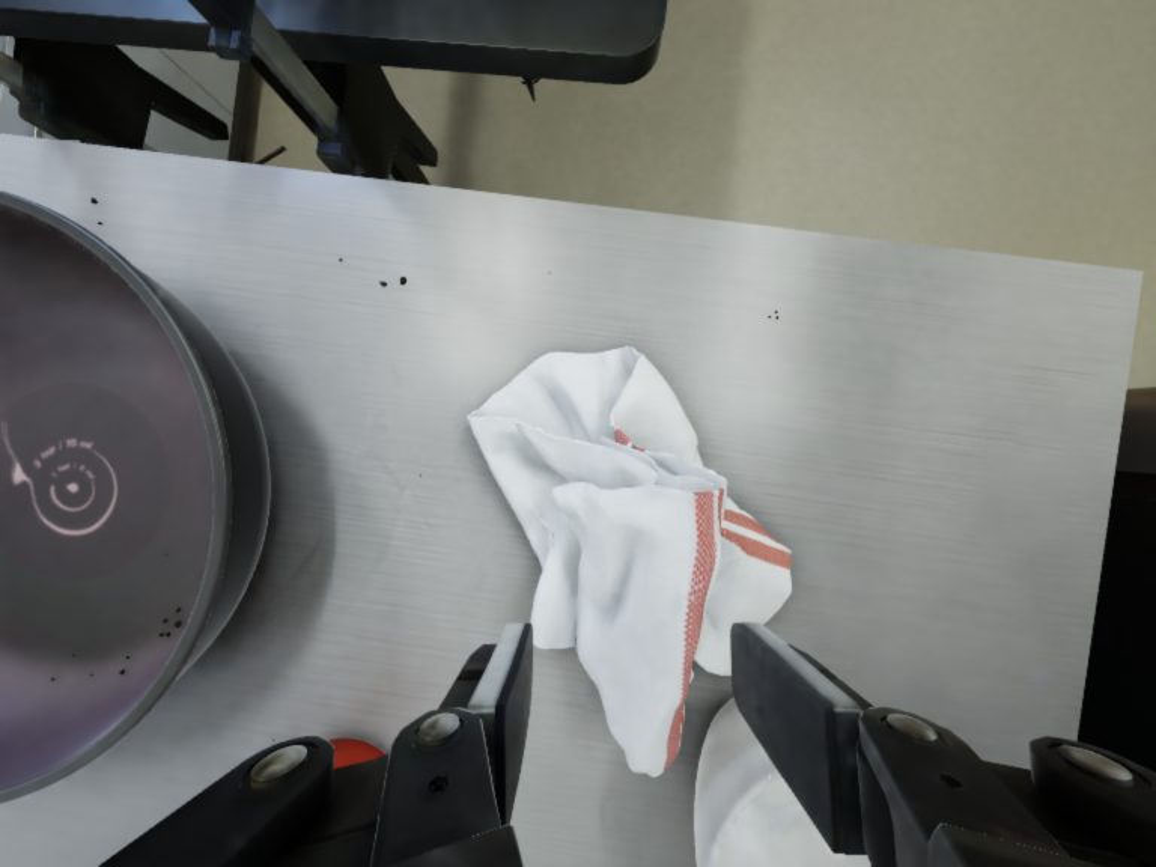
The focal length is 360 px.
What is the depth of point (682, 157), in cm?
113.2
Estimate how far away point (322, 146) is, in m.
0.226
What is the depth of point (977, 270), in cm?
22.1
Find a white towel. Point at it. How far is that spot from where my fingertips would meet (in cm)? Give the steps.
Where the fingertips would meet: at (628, 653), depth ≈ 9.8 cm
White towel: at (632, 548), depth ≈ 15.4 cm
Ahead = object depth − fingertip depth = 15.4 − 9.8 = 5.6 cm
Right of the fingertips ≈ 1.0 cm
Down from the fingertips ≈ -1.1 cm
Total distance = √(ahead² + right² + down²) = √(5.6² + 1.0² + (-1.1)²) = 5.8 cm
